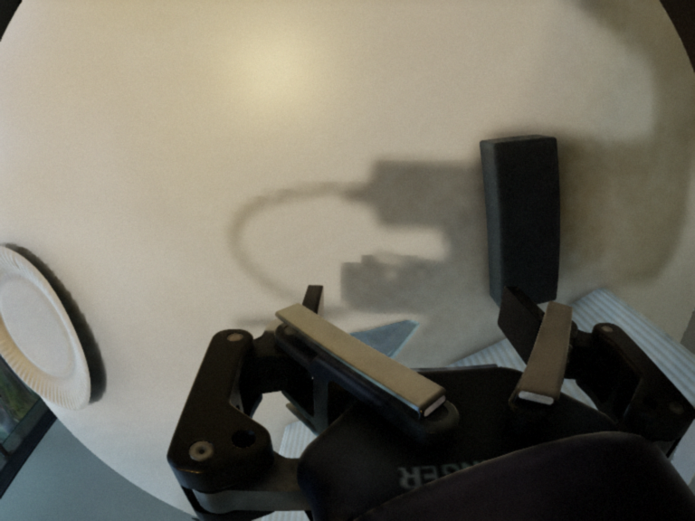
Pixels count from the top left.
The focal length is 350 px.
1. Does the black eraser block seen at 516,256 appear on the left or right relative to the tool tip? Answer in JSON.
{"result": "right"}
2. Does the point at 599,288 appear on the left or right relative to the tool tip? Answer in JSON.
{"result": "right"}
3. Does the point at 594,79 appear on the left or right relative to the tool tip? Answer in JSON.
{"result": "right"}
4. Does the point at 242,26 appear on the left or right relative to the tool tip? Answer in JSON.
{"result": "left"}
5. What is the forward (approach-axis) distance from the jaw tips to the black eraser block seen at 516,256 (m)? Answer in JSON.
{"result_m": 0.057}
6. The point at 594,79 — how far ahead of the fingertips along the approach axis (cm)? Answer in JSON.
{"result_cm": 7.8}
